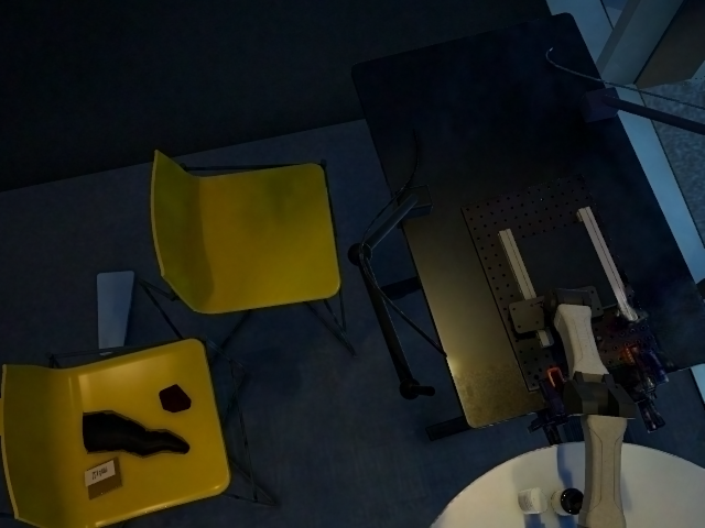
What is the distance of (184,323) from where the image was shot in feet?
9.113

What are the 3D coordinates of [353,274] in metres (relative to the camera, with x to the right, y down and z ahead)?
(0.002, 0.039, 2.844)

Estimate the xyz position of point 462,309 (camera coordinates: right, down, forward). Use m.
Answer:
(0.248, 0.103, 1.713)

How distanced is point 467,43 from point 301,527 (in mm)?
1632

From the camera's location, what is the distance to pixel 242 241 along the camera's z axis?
2.133 metres

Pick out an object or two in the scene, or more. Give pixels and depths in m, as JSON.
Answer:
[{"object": "flat dark maroon pentagon", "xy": [176, 399], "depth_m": 1.969}, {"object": "bottle", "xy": [568, 503], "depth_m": 1.441}, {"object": "small brown box", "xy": [104, 482], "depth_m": 1.878}, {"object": "yellow seat", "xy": [282, 244], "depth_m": 2.127}, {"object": "flat blue-grey panel", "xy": [117, 301], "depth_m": 2.787}]

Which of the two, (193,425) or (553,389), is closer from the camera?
(553,389)

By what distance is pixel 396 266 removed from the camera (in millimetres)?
2854

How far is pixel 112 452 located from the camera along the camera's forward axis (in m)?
1.929

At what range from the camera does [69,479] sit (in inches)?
74.10

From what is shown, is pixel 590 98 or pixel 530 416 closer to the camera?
pixel 590 98

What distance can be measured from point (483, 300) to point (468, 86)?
1.854 ft

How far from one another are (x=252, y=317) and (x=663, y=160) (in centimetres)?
172.2

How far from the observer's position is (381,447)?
2.624 meters

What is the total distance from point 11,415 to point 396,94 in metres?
1.202

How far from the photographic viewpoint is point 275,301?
204.0 centimetres

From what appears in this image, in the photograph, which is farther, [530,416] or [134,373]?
[530,416]

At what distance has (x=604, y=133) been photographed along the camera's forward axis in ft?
6.105
